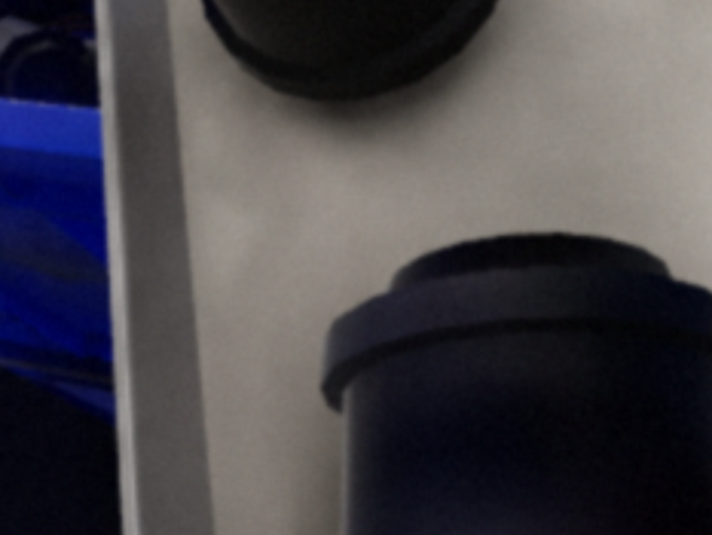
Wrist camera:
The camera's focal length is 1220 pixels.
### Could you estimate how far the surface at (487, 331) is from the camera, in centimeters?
11.4 centimeters

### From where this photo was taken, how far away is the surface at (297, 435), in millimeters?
161 millimeters

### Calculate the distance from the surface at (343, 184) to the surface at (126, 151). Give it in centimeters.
3.1 centimeters

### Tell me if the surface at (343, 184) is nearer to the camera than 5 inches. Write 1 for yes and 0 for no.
0

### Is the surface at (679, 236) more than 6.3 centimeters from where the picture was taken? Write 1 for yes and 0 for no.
1

